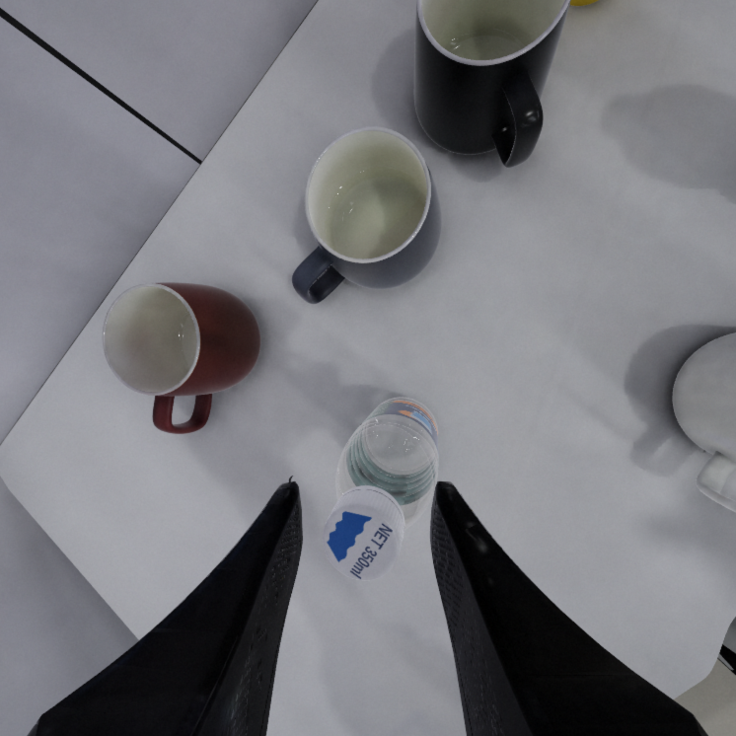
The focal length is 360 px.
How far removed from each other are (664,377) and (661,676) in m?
0.237

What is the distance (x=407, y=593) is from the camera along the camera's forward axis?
322 mm

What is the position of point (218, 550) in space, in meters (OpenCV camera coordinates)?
(-0.148, 0.179, 0.355)

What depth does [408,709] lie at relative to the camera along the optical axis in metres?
0.330

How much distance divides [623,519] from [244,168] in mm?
431

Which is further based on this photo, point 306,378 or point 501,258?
point 306,378

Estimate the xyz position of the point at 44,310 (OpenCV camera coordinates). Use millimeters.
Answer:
(-288, -52, 319)

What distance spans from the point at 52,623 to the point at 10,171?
41.6cm

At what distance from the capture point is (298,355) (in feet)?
1.062

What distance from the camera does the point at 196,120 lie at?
0.294 meters

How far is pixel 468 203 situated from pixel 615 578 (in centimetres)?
32.0

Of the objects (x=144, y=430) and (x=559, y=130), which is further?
(x=144, y=430)

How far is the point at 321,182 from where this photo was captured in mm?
243

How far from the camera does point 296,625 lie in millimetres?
345

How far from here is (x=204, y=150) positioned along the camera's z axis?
1.050 feet

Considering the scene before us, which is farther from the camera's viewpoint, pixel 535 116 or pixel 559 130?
pixel 559 130

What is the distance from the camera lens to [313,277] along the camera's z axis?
0.792 ft
